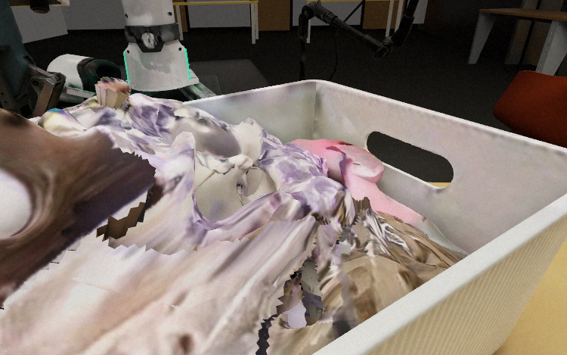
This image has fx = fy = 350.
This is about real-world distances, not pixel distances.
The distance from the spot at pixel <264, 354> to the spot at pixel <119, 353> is 125 millimeters.
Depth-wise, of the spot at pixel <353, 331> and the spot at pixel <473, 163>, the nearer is the spot at pixel <353, 331>.
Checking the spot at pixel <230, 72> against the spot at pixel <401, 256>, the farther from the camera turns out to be the spot at pixel <230, 72>.
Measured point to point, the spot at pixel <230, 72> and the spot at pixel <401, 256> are 1177 millimeters apart.
